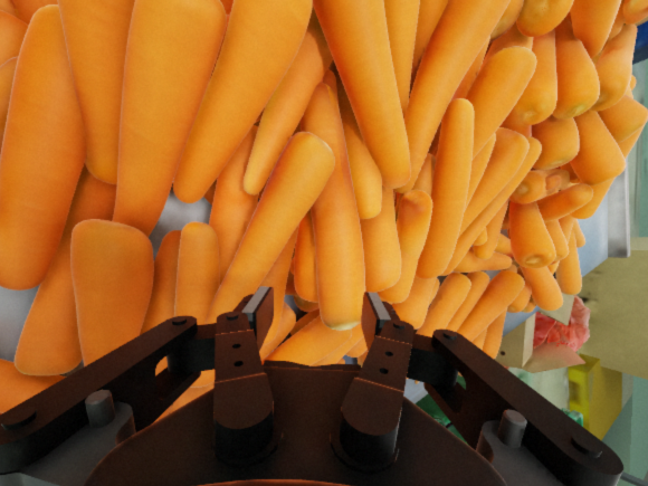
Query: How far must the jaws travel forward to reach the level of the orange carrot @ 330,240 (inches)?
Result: 2.8
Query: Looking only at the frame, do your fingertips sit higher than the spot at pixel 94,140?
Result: No
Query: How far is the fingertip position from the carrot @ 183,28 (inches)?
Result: 6.3
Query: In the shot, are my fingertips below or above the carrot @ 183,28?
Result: Below
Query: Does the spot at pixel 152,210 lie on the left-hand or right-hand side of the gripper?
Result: left
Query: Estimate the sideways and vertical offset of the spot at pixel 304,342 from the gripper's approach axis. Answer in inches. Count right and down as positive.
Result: (-0.7, 3.2)
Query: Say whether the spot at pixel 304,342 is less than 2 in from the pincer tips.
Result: No
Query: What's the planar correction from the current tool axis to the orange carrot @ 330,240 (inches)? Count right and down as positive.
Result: (0.3, -1.0)
